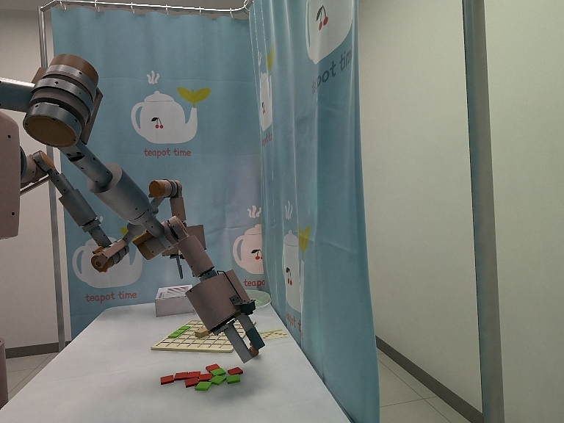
point column 393, row 90 camera range	2.2 m.
farther target (point column 547, row 302, point column 451, row 346)	Point column 451, row 346.
point column 440, row 31 / point column 393, row 90 distance	0.5 m.
point column 451, row 346 / point column 528, row 349 distance	0.5 m.
point column 528, row 349 depth estimate	1.4 m.
distance from camera to point column 440, row 31	1.8 m.
point column 458, row 314 vs point column 520, row 369 closest	Point column 520, row 369.
